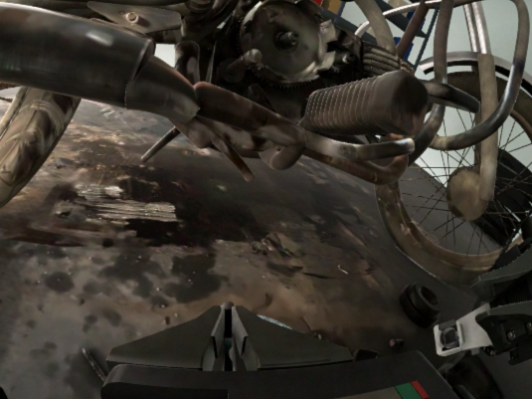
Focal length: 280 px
Is the footrest rubber @ <367, 104> leftward or rightward of the gripper? Answer: Right
If the end effector travels 100 mm straight along where it's pointed, does it stop short of the motorcycle exhaust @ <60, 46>? Answer: No
Move the jaws to point at the motorcycle exhaust: how far each way? Report lengths in millimeters. Answer: Left 117 mm / up 161 mm
